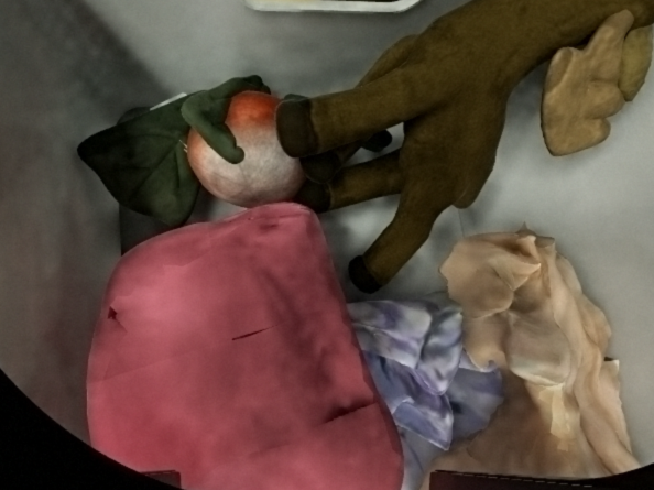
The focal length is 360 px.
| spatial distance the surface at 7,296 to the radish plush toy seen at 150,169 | 9.6 centimetres |
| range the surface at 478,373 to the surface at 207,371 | 17.2 centimetres |
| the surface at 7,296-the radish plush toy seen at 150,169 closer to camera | the surface at 7,296 |
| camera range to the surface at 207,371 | 14.1 centimetres |
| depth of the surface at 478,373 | 23.6 centimetres |
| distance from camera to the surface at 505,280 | 20.3 centimetres |
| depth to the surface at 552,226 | 23.6 centimetres |
